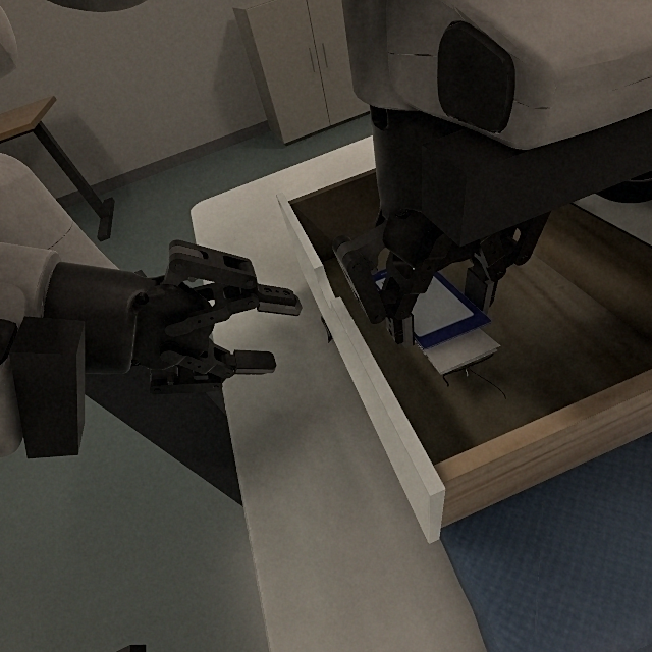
Next: the point at 438,635 or the point at 177,573, which is closer to the camera?

The point at 438,635.

i need the depth for the point at 332,194
Roughly is fine. Say it as you would aloud.

Thirty-seven centimetres.

I'm trying to tell which is farther from the camera, the point at 496,204 or the product tag at 448,322.

The product tag at 448,322.

What margin of depth does the point at 277,177 have over the point at 398,582? Roughly is fine. Say it as you would aloud.

Fifty centimetres.

So how far is the point at 438,635 from the product tag at 448,322? Roughly is fine. Say it as you would aloud.

Twenty-one centimetres.

